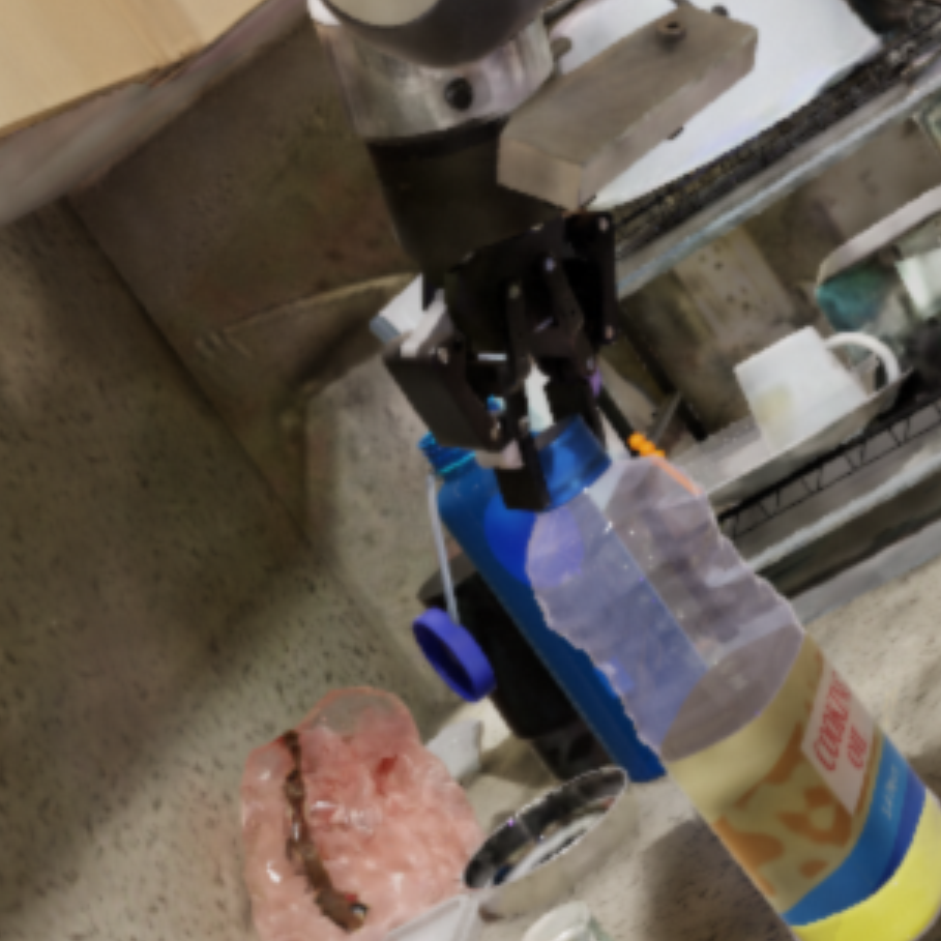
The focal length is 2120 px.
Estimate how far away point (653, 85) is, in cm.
80.8
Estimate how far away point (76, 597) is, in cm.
160.9
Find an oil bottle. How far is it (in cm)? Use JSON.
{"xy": [687, 681], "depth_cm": 91.9}
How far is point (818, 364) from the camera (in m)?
1.57
